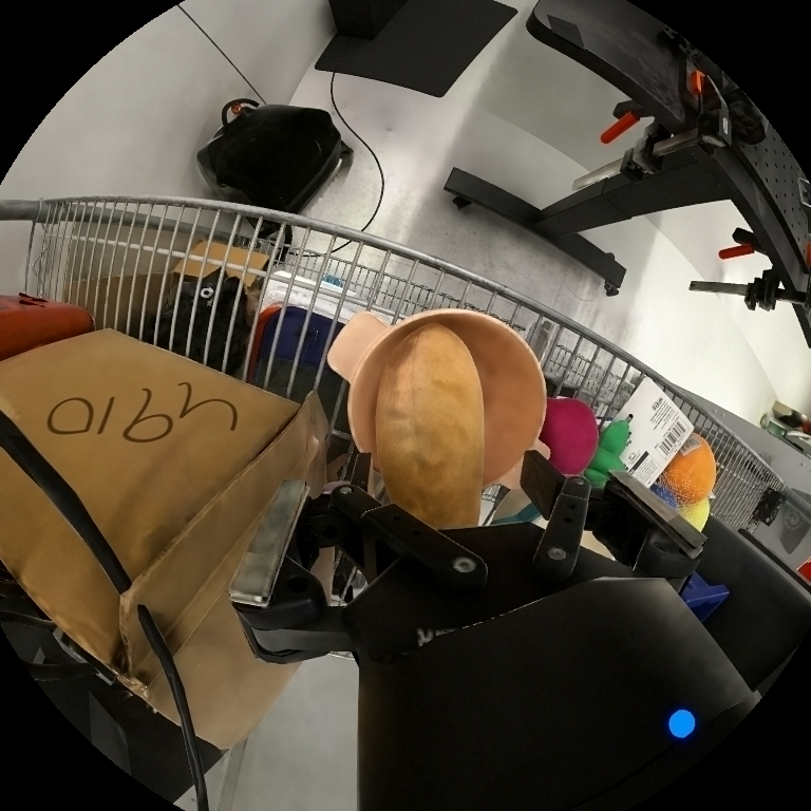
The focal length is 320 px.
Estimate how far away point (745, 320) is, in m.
0.880
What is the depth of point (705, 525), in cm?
27.4
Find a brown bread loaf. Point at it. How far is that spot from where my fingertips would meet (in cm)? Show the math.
Where the fingertips would meet: pixel (446, 461), depth ≈ 17.3 cm
Brown bread loaf: pixel (426, 417), depth ≈ 16.2 cm
Ahead = object depth − fingertip depth = 16.2 − 17.3 = -1.1 cm
Right of the fingertips ≈ -1.2 cm
Down from the fingertips ≈ -2.5 cm
Total distance = √(ahead² + right² + down²) = √((-1.1)² + (-1.2)² + (-2.5)²) = 3.0 cm
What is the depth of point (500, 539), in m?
0.089
